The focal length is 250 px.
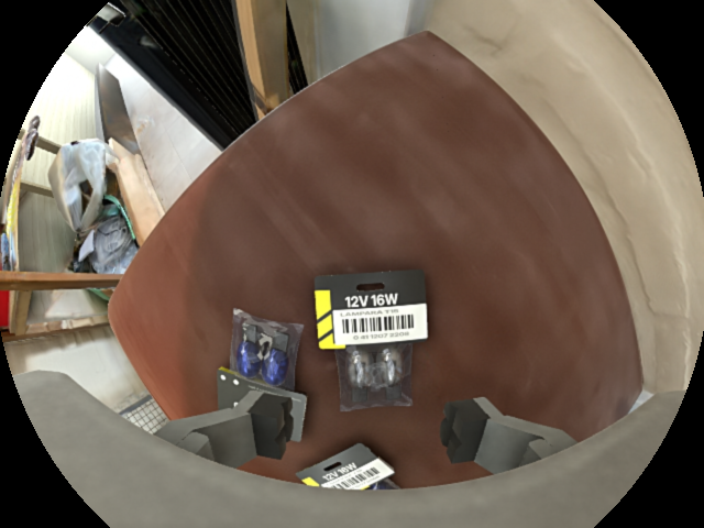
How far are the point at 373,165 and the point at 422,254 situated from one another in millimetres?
60

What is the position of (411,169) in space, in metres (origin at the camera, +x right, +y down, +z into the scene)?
(0.036, -0.056, 0.137)

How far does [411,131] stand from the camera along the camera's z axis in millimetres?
138

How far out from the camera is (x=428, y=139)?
138 mm

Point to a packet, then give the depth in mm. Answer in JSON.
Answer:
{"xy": [372, 342], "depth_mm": 125}

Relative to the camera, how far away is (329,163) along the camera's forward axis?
0.455 ft

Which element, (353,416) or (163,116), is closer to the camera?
(353,416)

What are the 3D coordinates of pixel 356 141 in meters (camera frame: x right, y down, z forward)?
(0.003, -0.075, 0.139)

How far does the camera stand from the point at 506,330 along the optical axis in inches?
5.21

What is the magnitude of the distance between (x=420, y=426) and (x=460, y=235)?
0.123 m

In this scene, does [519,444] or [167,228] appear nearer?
[519,444]

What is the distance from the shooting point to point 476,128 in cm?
13.7

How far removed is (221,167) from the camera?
0.141m

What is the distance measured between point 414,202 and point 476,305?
2.82 inches

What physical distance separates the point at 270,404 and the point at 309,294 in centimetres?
7.5

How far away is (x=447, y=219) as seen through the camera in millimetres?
136

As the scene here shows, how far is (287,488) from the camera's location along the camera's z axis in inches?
1.02

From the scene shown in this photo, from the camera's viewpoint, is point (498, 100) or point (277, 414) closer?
point (277, 414)
